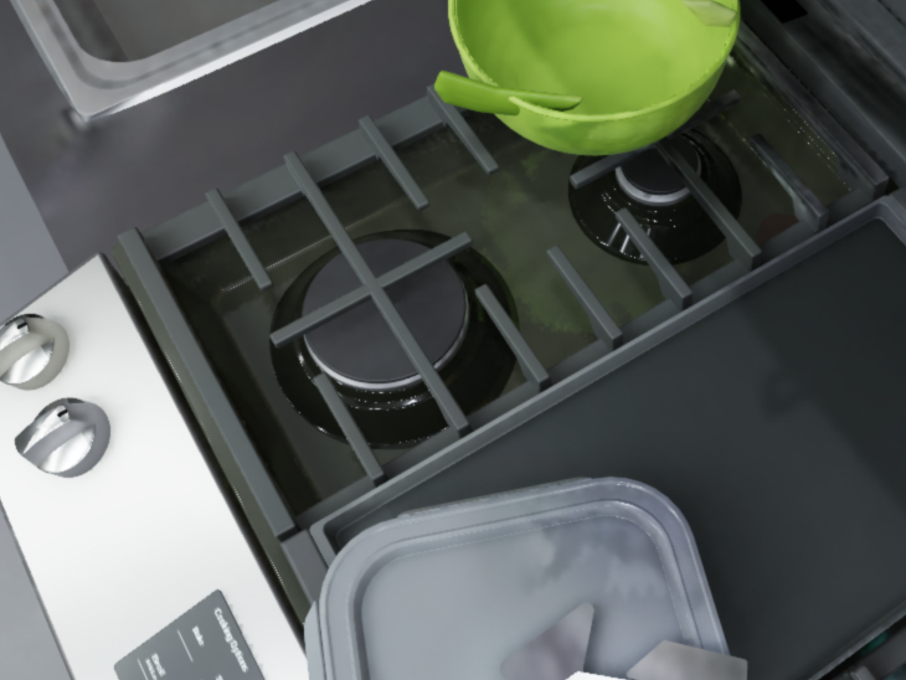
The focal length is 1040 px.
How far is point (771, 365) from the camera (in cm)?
67.6
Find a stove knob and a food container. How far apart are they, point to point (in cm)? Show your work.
Stove knob: pixel (9, 357), depth ≈ 66.9 cm
Food container: pixel (559, 655), depth ≈ 52.1 cm
Offset in the image plane ≈ 38.9 cm
Depth offset = 66.9 - 52.1 = 14.8 cm
Straight-line distance = sqrt(offset in the image plane^2 + depth offset^2) = sqrt(38.9^2 + 14.8^2) = 41.6 cm
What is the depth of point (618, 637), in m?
0.537
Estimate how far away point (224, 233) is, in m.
0.726
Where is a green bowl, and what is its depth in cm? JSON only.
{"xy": [613, 13], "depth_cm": 78.9}
